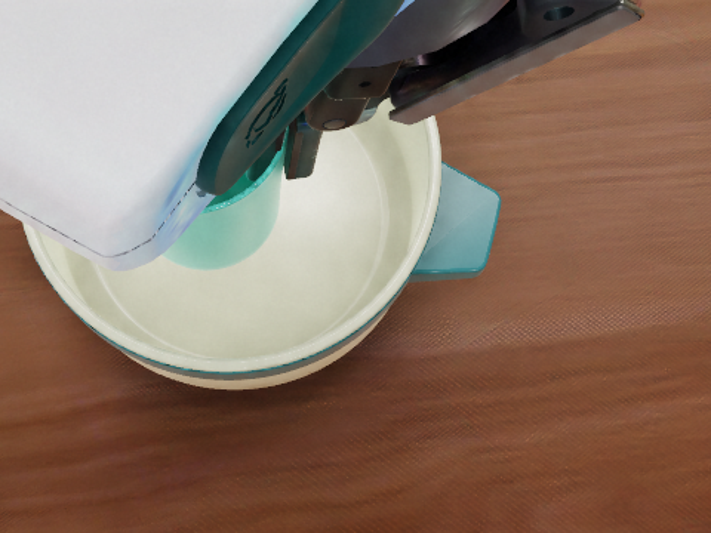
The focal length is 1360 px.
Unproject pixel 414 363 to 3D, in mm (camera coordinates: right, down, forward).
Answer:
(19, 32, 445)

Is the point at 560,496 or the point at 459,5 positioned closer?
the point at 459,5

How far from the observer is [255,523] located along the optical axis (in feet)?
1.412

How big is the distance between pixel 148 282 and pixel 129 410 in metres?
0.043

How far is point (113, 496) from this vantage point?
431 millimetres

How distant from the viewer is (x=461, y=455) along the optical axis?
43.8 centimetres

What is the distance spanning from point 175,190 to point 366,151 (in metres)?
0.342

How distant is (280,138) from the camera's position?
0.993 feet

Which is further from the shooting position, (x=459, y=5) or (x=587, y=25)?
(x=587, y=25)

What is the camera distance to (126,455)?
0.434 meters

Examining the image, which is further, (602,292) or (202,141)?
(602,292)

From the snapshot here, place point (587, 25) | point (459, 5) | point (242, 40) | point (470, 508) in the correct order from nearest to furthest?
point (242, 40) < point (459, 5) < point (587, 25) < point (470, 508)

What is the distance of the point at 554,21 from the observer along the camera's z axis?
25.7cm

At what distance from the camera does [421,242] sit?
0.394 meters

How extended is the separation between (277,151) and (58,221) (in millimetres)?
192

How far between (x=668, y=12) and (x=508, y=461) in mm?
169

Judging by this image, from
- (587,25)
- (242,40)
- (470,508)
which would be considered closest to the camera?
(242,40)

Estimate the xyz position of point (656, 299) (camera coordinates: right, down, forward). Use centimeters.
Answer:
(10.0, 1.1, 45.4)

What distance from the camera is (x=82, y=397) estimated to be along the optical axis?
1.438ft

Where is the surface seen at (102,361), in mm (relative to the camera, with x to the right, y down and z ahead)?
(-82, 31, 441)

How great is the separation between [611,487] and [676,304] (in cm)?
6.5

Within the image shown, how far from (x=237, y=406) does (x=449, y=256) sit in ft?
0.300

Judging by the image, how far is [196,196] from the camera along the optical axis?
0.130 metres
